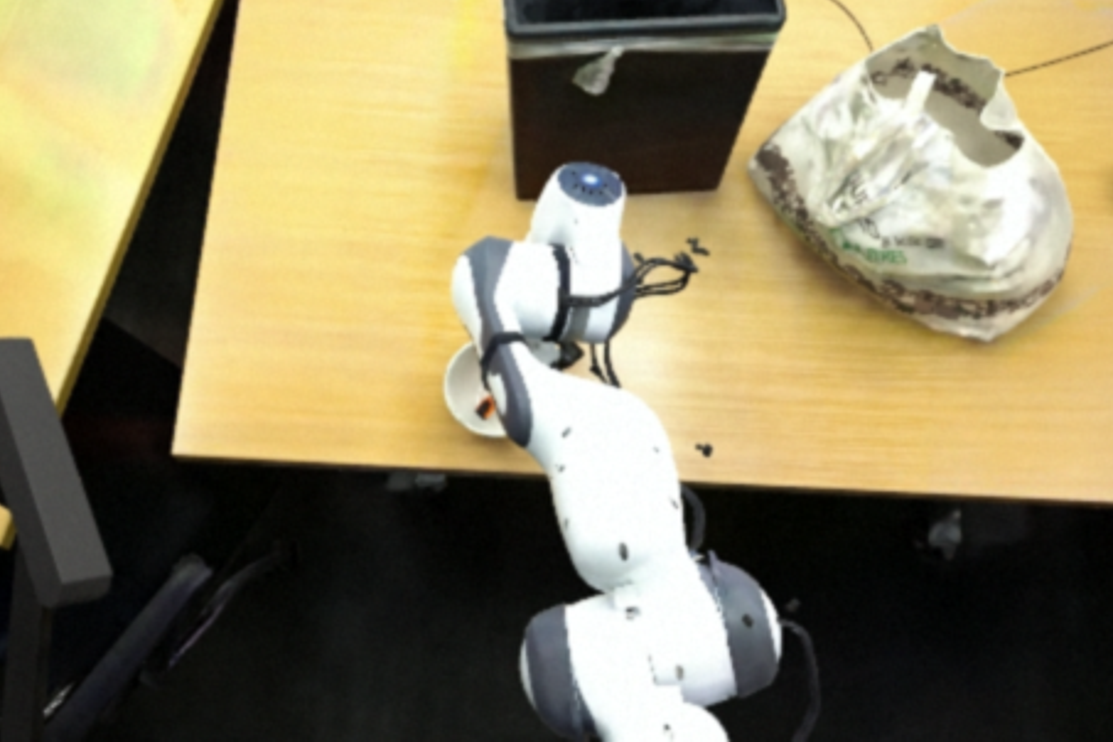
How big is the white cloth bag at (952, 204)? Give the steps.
True size ≈ 39.1 cm
Edges: (830, 82), (1046, 298)
Size in pixels = sqrt((1046 - 830)^2 + (298 - 82)^2) = 305 px
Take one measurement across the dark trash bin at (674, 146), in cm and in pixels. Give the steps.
True size ≈ 28.4 cm
Edges: (511, 128), (744, 118)
Size in pixels = sqrt((744 - 511)^2 + (128 - 118)^2) = 233 px
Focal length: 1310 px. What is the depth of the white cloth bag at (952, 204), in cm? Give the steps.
Distance from the camera = focal length * true size / size in pixels = 1310 * 39.1 / 305 = 167.9 cm
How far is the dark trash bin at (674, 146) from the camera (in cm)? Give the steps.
Distance from the camera = focal length * true size / size in pixels = 1310 * 28.4 / 233 = 159.7 cm
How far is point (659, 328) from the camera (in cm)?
170.9
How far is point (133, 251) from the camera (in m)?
2.507
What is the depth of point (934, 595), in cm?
234.5
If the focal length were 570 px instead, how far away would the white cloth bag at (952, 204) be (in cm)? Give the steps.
Distance from the camera = focal length * true size / size in pixels = 570 * 39.1 / 305 = 73.1 cm
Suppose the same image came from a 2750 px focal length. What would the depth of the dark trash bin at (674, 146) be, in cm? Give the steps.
Distance from the camera = focal length * true size / size in pixels = 2750 * 28.4 / 233 = 335.2 cm
